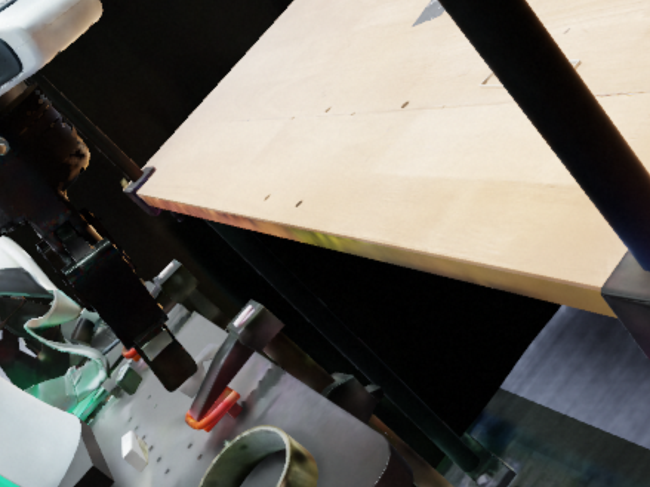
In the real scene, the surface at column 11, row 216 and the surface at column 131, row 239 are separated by 103 cm, point to point.
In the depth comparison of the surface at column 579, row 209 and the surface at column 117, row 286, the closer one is the surface at column 117, row 286.
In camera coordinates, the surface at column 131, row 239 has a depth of 144 cm.
